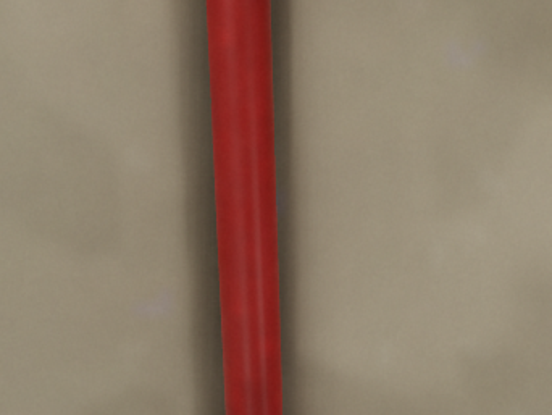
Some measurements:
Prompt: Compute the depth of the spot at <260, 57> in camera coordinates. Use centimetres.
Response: 17.3 cm

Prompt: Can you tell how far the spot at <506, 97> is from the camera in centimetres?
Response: 18.7 cm

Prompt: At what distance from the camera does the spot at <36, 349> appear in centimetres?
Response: 20.1 cm

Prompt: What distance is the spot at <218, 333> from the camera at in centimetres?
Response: 20.1 cm

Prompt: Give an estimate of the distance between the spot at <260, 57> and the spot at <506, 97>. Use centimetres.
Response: 4.7 cm

